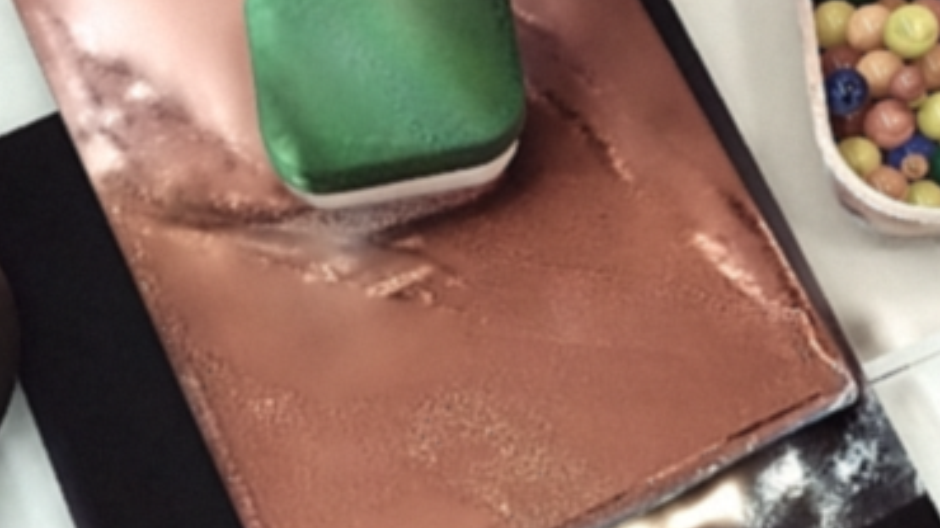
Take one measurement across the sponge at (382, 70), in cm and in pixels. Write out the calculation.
Actual size ~ 9.3 cm
Endpoints: (254, 89), (518, 50)
Size in the image = sqrt((518 - 254)**2 + (89 - 50)**2) = 267 px
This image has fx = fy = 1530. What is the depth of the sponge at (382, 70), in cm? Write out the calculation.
Distance = focal length * actual size / size in the image = 1530 * 9.3 / 267 = 53.3 cm
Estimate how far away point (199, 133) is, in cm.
58.6
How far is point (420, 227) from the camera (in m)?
0.569
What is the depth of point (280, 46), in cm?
53.7
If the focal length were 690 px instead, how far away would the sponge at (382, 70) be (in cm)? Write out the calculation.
Distance = focal length * actual size / size in the image = 690 * 9.3 / 267 = 24.0 cm
